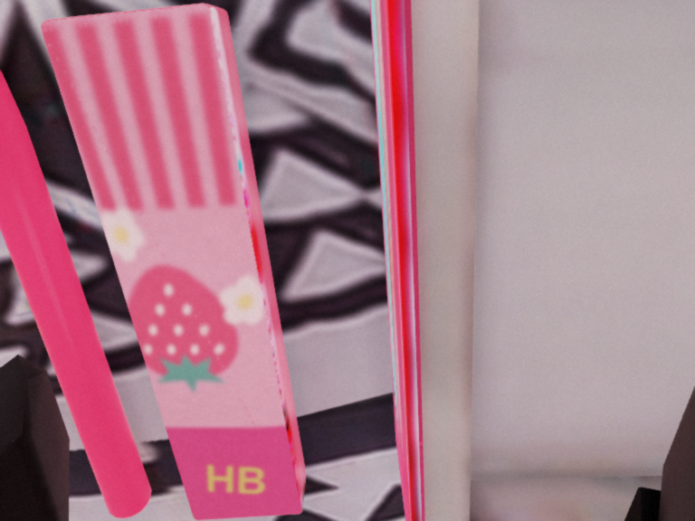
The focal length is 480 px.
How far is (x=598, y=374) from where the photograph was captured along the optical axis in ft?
0.424

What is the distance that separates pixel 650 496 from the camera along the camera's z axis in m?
0.075

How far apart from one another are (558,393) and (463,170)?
0.077m

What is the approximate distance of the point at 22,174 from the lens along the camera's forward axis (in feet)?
0.442

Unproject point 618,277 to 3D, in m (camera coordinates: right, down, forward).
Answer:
(0.066, 0.004, 0.118)

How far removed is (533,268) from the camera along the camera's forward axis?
0.117 metres

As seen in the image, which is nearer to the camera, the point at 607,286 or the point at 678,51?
the point at 678,51

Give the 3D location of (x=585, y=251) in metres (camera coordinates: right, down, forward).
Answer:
(0.056, -0.002, 0.115)

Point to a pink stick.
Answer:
(99, 421)

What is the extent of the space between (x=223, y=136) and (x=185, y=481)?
0.411 feet

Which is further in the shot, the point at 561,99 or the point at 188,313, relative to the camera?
the point at 188,313

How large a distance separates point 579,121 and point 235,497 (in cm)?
16.6

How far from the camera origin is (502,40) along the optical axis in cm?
9.7

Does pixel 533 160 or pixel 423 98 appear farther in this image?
pixel 533 160

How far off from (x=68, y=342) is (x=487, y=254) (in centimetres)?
13.1

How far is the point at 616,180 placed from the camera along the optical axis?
10.8 centimetres

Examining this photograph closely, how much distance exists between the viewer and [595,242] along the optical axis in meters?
0.114

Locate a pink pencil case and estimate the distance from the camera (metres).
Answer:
(205, 300), 0.145 metres

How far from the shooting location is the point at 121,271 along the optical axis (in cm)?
14.1
